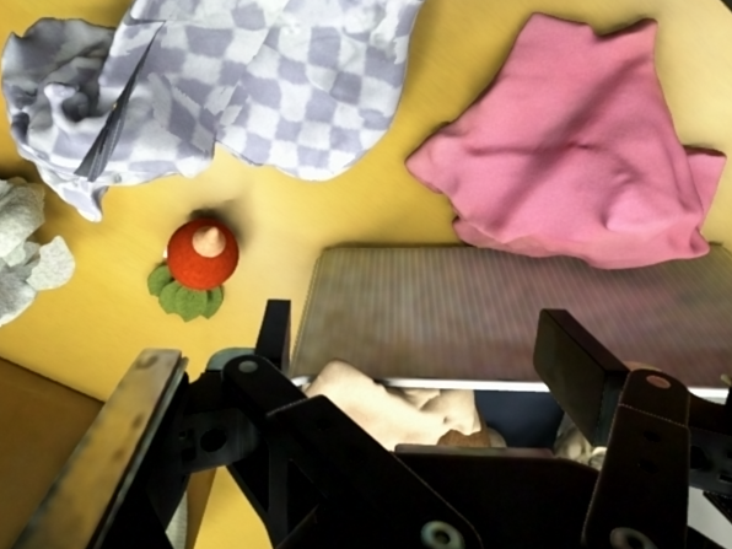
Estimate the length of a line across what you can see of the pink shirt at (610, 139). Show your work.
True span ≈ 19.5 cm
Endpoints: (460, 114), (726, 160)
Span in the image = √((726 - 460)² + (160 - 114)²) = 270 px
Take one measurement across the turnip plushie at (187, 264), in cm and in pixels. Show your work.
True span ≈ 5.8 cm
Endpoints: (164, 251), (222, 284)
Span in the image = √((222 - 164)² + (284 - 251)²) = 67 px
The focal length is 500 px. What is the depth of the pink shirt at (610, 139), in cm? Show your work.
Depth = focal length × true span / span in the image = 500 × 19.5 / 270 = 36.1 cm
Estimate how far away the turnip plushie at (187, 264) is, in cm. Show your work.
Depth = focal length × true span / span in the image = 500 × 5.8 / 67 = 43.3 cm
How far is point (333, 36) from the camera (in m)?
0.29
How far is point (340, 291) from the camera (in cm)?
41.0
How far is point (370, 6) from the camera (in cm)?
27.4
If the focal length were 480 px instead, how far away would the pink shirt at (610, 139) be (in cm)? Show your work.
Depth = focal length × true span / span in the image = 480 × 19.5 / 270 = 34.7 cm
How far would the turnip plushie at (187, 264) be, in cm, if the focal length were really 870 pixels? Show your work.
Depth = focal length × true span / span in the image = 870 × 5.8 / 67 = 75.3 cm
